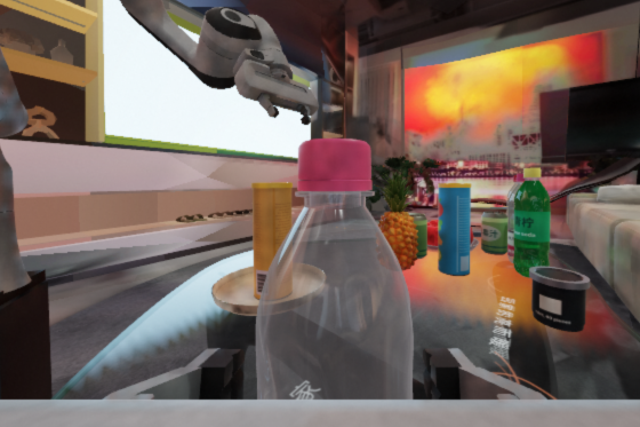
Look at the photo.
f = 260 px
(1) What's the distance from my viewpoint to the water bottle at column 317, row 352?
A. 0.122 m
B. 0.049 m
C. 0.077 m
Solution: C
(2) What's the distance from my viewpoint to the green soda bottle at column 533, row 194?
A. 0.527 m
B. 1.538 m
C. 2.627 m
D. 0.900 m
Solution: A
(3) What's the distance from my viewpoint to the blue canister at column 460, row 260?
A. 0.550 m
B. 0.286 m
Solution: A
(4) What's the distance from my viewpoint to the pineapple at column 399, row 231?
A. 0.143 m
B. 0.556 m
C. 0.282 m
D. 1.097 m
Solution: B
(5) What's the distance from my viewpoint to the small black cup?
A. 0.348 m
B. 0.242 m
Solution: A
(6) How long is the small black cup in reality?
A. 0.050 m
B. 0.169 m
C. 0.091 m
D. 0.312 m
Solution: C
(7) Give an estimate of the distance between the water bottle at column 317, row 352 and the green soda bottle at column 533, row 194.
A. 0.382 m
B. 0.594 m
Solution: B
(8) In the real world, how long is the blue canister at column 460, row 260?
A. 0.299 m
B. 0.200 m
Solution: B
